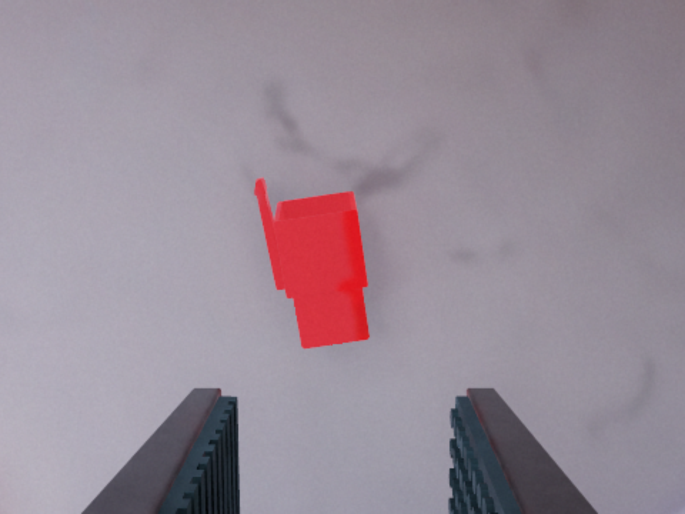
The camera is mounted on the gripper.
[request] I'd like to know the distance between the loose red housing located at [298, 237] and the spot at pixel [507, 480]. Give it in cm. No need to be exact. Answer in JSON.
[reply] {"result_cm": 7}
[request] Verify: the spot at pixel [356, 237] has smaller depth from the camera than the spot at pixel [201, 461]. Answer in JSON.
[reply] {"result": false}
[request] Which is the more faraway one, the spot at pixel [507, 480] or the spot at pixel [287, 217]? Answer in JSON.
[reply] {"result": "spot at pixel [287, 217]"}
